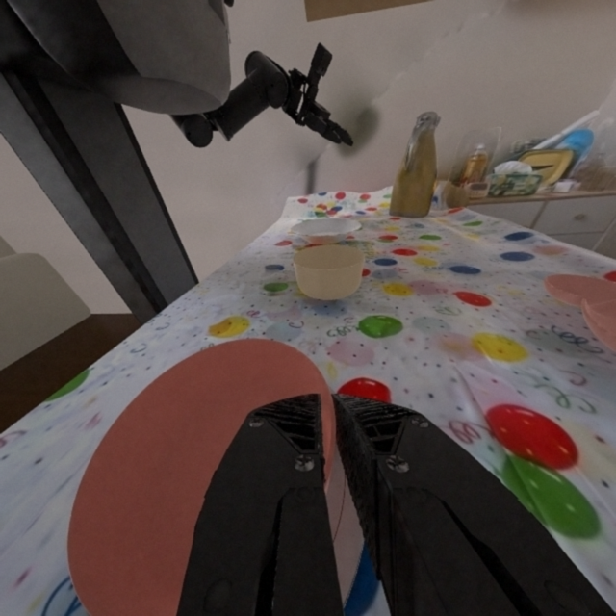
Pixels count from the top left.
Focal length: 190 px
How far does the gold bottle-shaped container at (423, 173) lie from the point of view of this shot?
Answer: roughly 60.9 centimeters
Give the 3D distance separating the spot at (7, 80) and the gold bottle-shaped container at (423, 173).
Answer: roughly 84.0 centimeters
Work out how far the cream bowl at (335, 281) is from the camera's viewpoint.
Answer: roughly 26.2 centimeters
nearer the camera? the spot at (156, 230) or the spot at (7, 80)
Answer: the spot at (7, 80)
